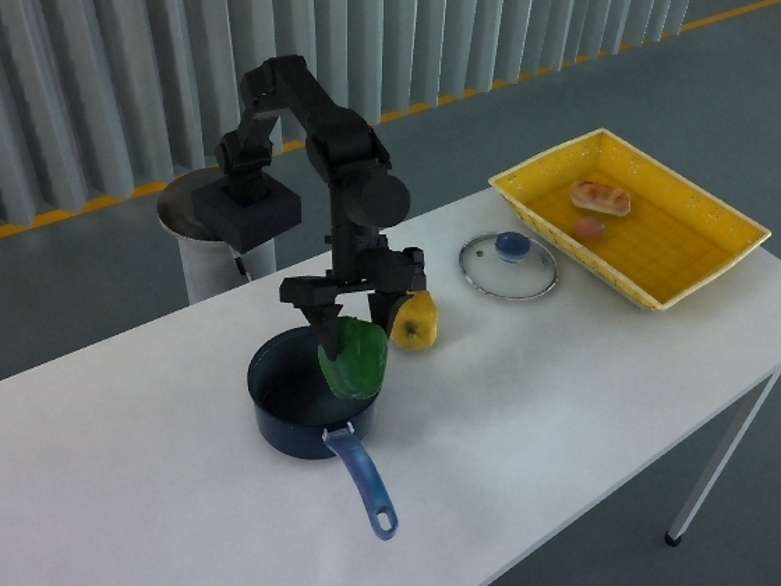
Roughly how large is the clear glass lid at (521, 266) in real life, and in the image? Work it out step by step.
Real size ≈ 17.2 cm
Edges: (458, 266), (557, 266)
Size in pixels = 557 − 458 = 99 px
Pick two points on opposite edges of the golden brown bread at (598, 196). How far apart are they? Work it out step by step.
Real size ≈ 11.5 cm
Edges: (569, 190), (630, 204)
Size in pixels = √((630 − 569)² + (204 − 190)²) = 63 px
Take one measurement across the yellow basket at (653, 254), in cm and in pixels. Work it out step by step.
Real size ≈ 40.9 cm
Edges: (527, 159), (717, 276)
Size in pixels = √((717 − 527)² + (276 − 159)²) = 223 px
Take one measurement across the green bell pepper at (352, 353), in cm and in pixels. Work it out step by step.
Real size ≈ 9.7 cm
Edges: (352, 317), (352, 397)
Size in pixels = 397 − 317 = 80 px
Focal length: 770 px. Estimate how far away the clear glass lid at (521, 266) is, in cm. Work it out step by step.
Depth = focal length × real size ÷ size in pixels = 770 × 17.2 ÷ 99 = 133.8 cm
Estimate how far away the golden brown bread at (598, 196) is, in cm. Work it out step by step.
Depth = focal length × real size ÷ size in pixels = 770 × 11.5 ÷ 63 = 140.6 cm
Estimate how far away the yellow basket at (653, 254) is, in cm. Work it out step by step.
Depth = focal length × real size ÷ size in pixels = 770 × 40.9 ÷ 223 = 141.2 cm
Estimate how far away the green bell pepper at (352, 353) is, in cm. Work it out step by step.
Depth = focal length × real size ÷ size in pixels = 770 × 9.7 ÷ 80 = 93.4 cm
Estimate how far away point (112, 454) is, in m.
0.978
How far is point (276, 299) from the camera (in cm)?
121.0
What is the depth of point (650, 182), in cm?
156.6
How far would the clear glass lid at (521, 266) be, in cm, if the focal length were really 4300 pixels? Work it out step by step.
Depth = focal length × real size ÷ size in pixels = 4300 × 17.2 ÷ 99 = 747.1 cm
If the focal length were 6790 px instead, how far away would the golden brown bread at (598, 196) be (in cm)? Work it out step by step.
Depth = focal length × real size ÷ size in pixels = 6790 × 11.5 ÷ 63 = 1239.4 cm
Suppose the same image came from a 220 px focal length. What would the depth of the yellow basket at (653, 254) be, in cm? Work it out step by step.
Depth = focal length × real size ÷ size in pixels = 220 × 40.9 ÷ 223 = 40.3 cm
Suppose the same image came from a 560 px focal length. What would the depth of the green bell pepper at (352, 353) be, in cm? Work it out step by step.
Depth = focal length × real size ÷ size in pixels = 560 × 9.7 ÷ 80 = 67.9 cm
